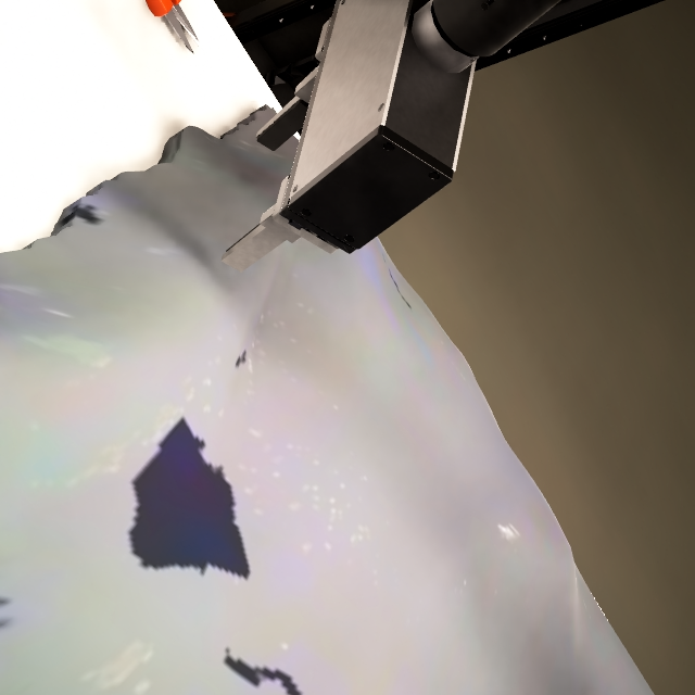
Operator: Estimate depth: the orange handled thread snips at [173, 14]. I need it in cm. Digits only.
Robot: 105.9
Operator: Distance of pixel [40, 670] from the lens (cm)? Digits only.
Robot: 79.2
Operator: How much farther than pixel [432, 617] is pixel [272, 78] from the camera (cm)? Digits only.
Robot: 76.0
